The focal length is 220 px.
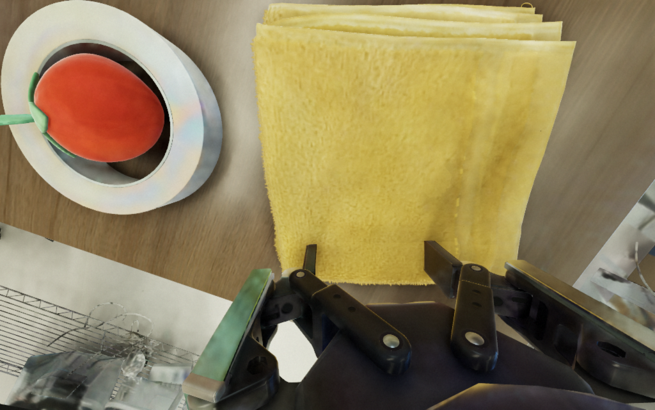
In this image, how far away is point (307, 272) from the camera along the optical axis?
0.115 meters

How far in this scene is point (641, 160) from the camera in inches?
6.10

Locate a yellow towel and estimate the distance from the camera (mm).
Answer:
(345, 177), 136 mm

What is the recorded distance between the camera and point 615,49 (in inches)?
5.46

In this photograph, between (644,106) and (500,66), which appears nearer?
(500,66)

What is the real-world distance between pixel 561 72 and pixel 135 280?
1373mm

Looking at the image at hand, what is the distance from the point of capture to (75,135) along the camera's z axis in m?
0.109

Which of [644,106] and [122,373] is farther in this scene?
[122,373]

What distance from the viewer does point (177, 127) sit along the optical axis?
12.8 centimetres

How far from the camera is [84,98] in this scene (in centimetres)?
10.3

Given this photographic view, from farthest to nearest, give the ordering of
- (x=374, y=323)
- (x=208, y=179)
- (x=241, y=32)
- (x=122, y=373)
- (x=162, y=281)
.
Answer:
(x=122, y=373) → (x=162, y=281) → (x=208, y=179) → (x=241, y=32) → (x=374, y=323)

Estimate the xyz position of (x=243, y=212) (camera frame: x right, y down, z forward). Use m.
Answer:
(-0.062, 0.005, 0.167)

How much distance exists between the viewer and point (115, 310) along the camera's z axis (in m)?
1.038

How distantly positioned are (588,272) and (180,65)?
1.507 meters

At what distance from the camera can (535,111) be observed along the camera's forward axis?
124 mm

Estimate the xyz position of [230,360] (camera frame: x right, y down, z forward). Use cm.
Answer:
(-2.8, 4.4, 6.4)

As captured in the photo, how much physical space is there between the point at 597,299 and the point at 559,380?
1.514 metres

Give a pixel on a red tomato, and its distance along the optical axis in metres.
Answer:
(121, 115), 0.114 metres

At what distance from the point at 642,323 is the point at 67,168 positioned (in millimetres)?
1912
